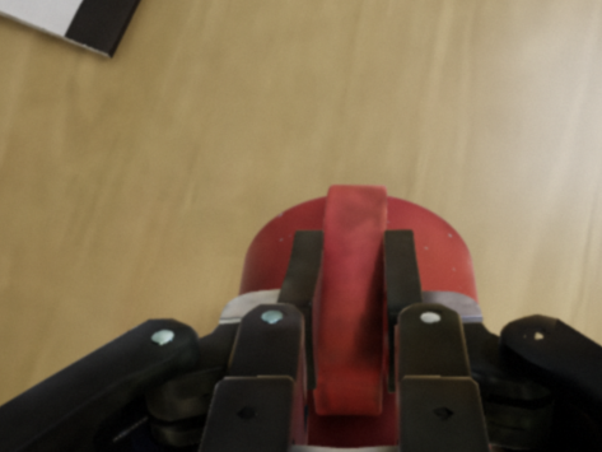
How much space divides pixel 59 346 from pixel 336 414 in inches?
7.80

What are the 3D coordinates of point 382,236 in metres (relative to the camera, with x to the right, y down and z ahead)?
(0.020, 0.003, 0.160)

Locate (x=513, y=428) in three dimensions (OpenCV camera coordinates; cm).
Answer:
(3.8, 3.6, 11.5)

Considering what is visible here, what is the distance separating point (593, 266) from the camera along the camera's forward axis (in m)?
0.297

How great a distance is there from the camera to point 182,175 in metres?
0.324

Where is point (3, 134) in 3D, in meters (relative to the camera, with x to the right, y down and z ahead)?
(-0.146, -0.045, 0.337)

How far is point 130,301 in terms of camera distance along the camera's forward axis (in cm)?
31.7

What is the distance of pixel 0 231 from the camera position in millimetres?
328

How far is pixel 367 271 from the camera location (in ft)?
0.500

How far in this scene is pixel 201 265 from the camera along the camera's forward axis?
12.44 inches

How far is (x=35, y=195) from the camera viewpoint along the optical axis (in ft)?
1.082

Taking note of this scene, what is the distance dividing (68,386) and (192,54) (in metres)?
0.254

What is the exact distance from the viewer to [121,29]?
0.336 meters

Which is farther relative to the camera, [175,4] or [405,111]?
[175,4]

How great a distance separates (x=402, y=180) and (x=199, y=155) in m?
0.100

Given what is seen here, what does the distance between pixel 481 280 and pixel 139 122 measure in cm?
18.4

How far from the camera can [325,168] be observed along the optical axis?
318mm

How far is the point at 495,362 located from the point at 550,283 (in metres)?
0.201

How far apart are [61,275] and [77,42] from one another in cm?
11.6
